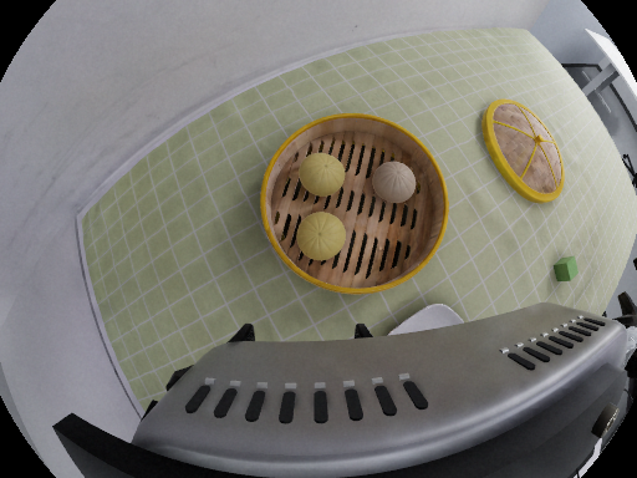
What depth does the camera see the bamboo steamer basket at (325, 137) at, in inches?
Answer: 12.4 inches
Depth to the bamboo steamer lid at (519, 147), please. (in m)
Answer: 0.297 meters
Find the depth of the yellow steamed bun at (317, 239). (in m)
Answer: 0.257 meters
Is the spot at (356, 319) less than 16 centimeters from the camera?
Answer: nope
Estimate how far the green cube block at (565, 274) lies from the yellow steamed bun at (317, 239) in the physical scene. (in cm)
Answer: 43.0 centimeters
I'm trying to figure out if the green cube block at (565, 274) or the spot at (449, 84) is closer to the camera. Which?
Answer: the green cube block at (565, 274)
